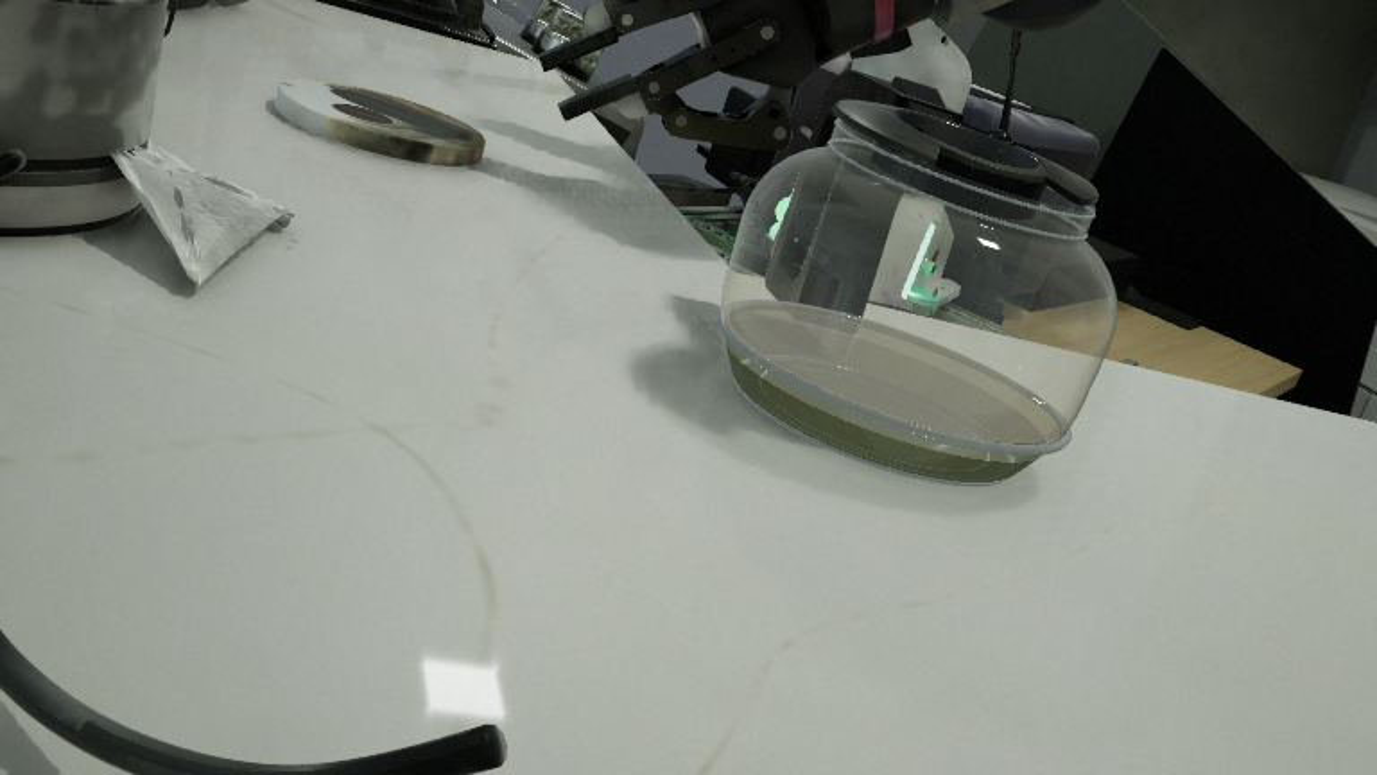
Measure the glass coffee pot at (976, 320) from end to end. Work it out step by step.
Physical size ≈ 12.2 cm
Endpoints: (744, 211), (1102, 361)
Size in the image = √((1102 − 744)² + (361 − 211)²) = 388 px
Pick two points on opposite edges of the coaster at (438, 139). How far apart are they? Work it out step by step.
Physical size ≈ 9.7 cm
Endpoints: (276, 95), (483, 151)
Size in the image = √((483 − 276)² + (151 − 95)²) = 214 px
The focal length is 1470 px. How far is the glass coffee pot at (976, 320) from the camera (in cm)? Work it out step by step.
Distance from the camera = focal length × physical size ÷ size in the image = 1470 × 12.2 ÷ 388 = 46.2 cm
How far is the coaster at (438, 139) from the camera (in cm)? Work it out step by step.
Distance from the camera = focal length × physical size ÷ size in the image = 1470 × 9.7 ÷ 214 = 66.6 cm
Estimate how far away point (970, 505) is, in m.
0.458
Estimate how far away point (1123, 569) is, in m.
0.446
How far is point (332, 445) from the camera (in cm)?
35.6
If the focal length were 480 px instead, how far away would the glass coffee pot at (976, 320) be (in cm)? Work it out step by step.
Distance from the camera = focal length × physical size ÷ size in the image = 480 × 12.2 ÷ 388 = 15.1 cm
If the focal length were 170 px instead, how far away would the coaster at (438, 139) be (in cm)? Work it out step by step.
Distance from the camera = focal length × physical size ÷ size in the image = 170 × 9.7 ÷ 214 = 7.7 cm
